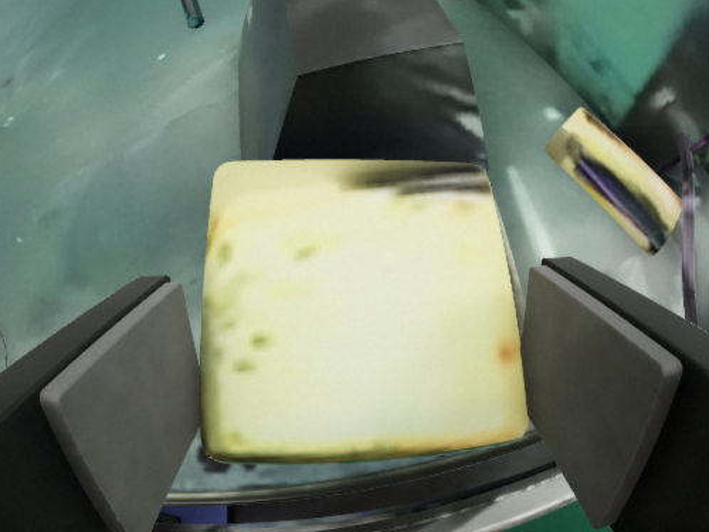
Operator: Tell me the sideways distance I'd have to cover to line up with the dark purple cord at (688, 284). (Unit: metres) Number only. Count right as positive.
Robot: 0.127
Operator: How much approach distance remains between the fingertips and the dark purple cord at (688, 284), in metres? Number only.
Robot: 0.042
